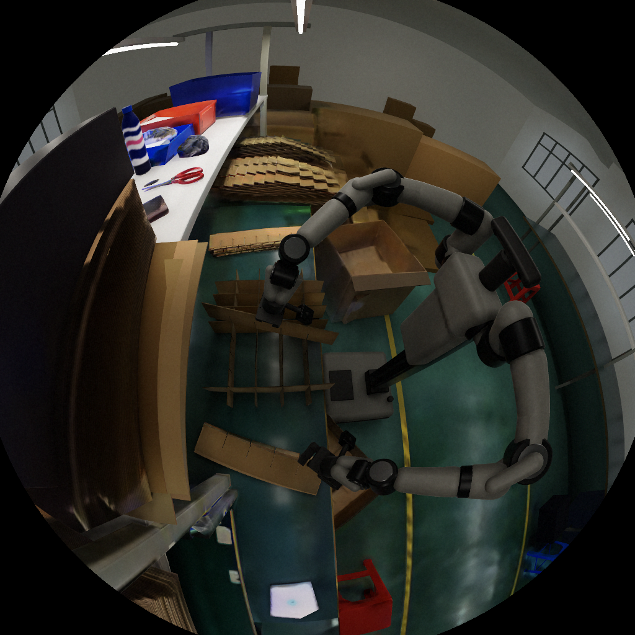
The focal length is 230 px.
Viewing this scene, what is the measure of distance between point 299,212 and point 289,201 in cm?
8.8

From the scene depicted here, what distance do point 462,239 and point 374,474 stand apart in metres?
0.583

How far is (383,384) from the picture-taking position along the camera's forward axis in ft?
4.193

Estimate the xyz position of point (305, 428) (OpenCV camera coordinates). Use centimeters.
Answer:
(-4.1, 37.6, 73.3)

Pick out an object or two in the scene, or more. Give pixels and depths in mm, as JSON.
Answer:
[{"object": "striped bottle", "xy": [142, 164], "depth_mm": 470}]

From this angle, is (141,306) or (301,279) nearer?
(141,306)

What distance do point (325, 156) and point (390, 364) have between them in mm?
1393

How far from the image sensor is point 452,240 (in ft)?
1.771

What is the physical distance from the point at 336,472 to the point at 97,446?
0.445 meters

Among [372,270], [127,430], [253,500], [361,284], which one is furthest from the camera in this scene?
[372,270]

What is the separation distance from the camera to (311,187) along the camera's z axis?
1.161 meters

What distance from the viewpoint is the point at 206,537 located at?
267 mm

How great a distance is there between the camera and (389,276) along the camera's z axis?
1399 mm

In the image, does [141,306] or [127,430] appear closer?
[127,430]

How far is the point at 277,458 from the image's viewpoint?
2.155 feet

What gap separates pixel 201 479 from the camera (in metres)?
0.588

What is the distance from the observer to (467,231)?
1.540ft

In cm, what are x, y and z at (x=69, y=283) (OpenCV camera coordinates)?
(-25.5, -3.5, 14.1)
